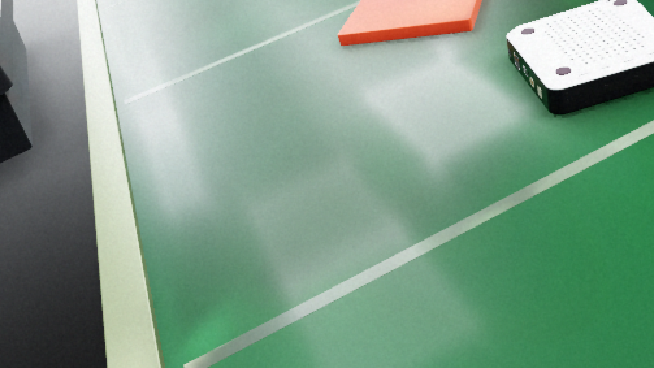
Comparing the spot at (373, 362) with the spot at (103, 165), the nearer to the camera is the spot at (373, 362).
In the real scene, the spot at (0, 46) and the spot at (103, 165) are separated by 19.9 cm, point to point.
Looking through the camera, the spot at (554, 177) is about 37.0 cm away.
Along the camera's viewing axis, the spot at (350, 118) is 49.8 cm out.
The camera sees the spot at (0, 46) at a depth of 63.7 cm.
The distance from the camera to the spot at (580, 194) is 35.2 cm.
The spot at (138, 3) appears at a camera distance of 94.9 cm.
